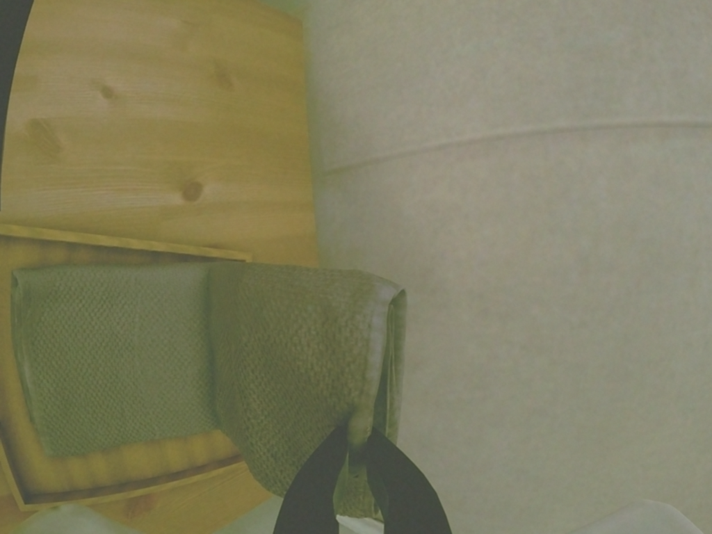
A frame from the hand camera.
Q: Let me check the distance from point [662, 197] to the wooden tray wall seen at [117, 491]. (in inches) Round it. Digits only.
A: 25
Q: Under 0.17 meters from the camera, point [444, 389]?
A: no
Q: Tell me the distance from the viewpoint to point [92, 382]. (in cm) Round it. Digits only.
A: 19
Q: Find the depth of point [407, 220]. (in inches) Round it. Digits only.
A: 16
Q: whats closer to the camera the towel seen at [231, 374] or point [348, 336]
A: point [348, 336]
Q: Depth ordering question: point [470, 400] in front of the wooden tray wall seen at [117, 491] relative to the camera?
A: no
